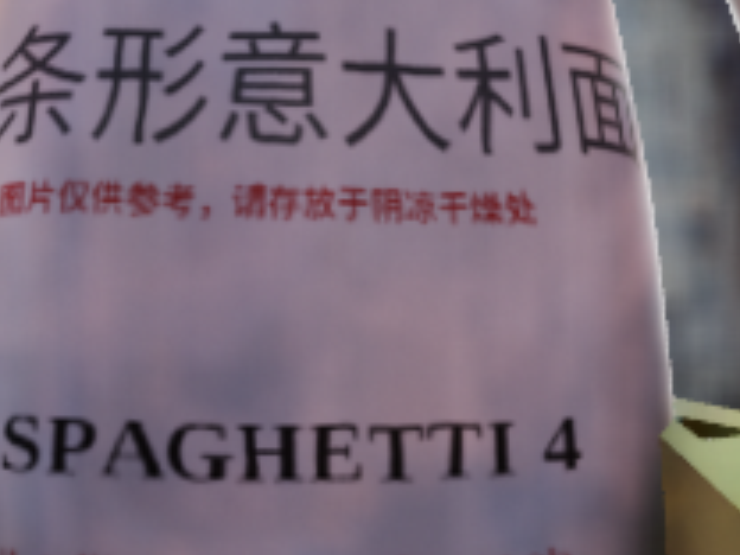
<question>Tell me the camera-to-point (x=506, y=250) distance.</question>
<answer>Roughly 8.3 cm</answer>
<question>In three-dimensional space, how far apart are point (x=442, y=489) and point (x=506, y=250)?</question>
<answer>Roughly 2.2 cm</answer>
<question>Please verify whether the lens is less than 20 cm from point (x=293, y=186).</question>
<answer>Yes</answer>
